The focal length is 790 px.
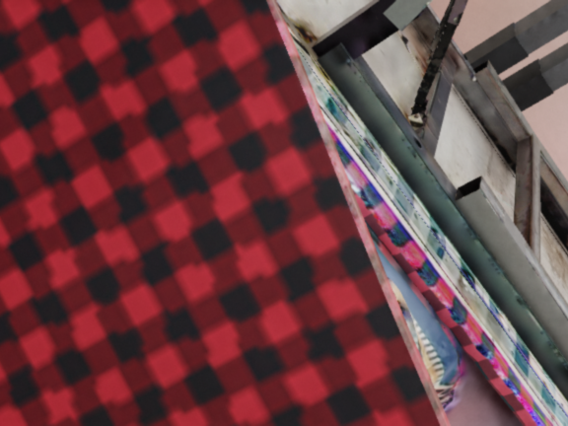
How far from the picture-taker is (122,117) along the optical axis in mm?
594

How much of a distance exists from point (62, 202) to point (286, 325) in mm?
198

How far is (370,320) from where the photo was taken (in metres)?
0.56

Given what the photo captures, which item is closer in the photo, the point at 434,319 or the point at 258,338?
the point at 258,338

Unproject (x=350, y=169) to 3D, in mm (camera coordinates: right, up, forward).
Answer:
(61, 40, 726)

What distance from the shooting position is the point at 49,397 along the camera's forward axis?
2.072ft

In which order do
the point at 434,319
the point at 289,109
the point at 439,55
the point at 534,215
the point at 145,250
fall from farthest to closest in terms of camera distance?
the point at 534,215, the point at 439,55, the point at 434,319, the point at 145,250, the point at 289,109

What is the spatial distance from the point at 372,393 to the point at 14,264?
0.30 m

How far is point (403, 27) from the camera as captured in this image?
74.6 centimetres

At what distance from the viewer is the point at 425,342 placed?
0.73 m

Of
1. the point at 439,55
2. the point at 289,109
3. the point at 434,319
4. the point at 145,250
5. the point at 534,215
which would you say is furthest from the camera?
the point at 534,215

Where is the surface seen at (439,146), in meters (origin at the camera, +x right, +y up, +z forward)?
(0.189, 0.081, 0.960)

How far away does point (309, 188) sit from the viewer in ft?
1.84

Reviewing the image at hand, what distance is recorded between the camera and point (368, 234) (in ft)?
1.84

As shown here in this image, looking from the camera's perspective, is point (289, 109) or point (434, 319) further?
point (434, 319)

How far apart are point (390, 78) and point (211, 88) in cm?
40.4

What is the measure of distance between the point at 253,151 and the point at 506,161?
0.68 m

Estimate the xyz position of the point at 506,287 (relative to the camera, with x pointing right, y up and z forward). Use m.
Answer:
(0.240, -0.080, 0.849)

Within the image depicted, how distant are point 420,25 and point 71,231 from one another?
652mm

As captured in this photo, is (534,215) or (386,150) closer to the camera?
(386,150)

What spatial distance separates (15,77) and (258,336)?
273 mm

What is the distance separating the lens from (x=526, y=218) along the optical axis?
0.94 m

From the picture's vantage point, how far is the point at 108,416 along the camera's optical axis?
619 millimetres
